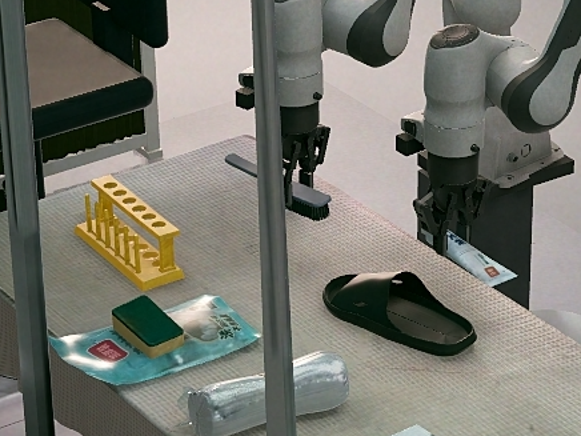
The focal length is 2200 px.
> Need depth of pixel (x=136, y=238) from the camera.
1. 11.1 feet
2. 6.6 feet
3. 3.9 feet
1. 11.1 feet
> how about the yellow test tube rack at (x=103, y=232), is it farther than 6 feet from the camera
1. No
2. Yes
2. Yes
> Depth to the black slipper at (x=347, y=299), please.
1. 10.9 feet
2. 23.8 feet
1. 10.9 feet
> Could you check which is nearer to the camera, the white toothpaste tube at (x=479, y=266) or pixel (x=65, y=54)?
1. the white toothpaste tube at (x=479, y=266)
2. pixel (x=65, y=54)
1. the white toothpaste tube at (x=479, y=266)
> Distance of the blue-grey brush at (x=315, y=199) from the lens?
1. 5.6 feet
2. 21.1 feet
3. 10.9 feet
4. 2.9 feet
3. 10.9 feet
